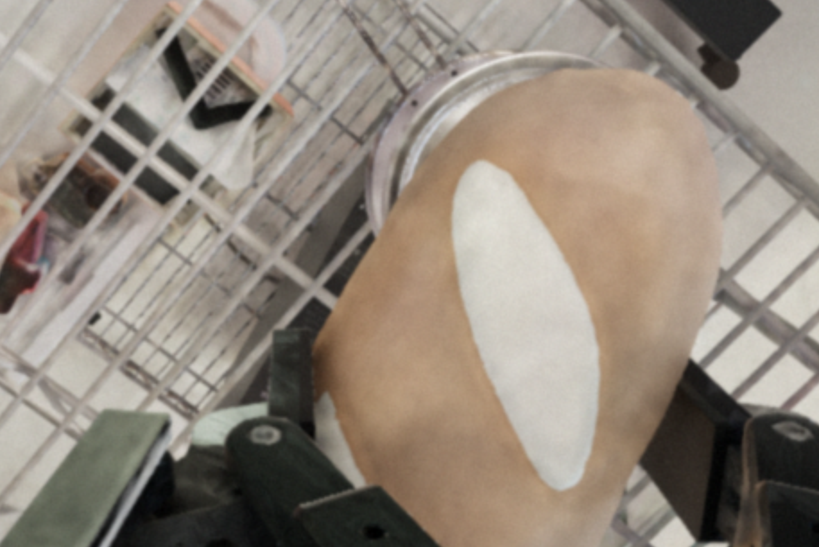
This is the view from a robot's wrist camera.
Q1. What planar nudge makes the fingers point straight at the metal bowl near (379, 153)?
A1. 0.3 centimeters to the left, 1.5 centimeters up.

Q2. Forward gap along the gripper's pointing direction between gripper tips and the metal bowl?
A. 14.0 centimeters B. 69.9 centimeters C. 23.9 centimeters D. 40.9 centimeters
A2. A

